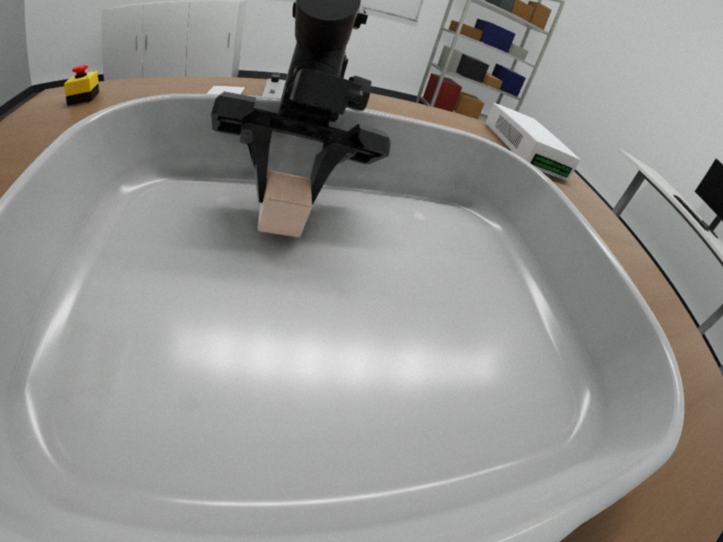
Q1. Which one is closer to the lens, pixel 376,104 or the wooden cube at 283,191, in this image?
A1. the wooden cube at 283,191

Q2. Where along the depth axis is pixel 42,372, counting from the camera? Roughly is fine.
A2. 18 centimetres

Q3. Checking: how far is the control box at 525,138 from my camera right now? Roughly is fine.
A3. 72 centimetres

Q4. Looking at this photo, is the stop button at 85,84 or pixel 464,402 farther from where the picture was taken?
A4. the stop button at 85,84

